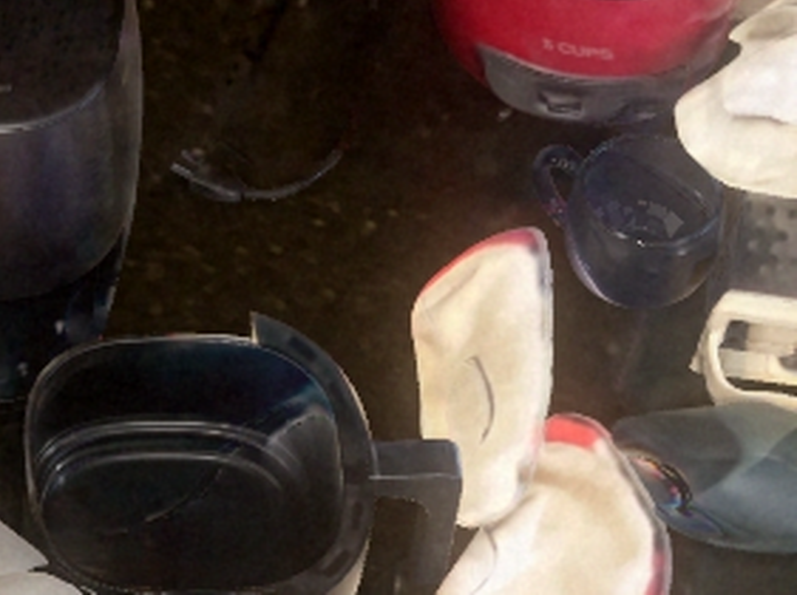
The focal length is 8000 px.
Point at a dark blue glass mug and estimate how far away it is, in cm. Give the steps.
Location: (656, 250)
Opposite edges: (628, 133), (628, 308)
Size in pixels = 308 - 133 = 175 px
True size ≈ 10.1 cm
Depth = focal length * true size / size in pixels = 8000 * 10.1 / 175 = 461.7 cm
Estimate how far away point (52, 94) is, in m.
4.366
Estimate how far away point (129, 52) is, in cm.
442.5
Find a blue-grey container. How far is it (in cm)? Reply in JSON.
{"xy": [750, 500], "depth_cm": 452.6}
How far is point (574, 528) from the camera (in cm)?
448.1
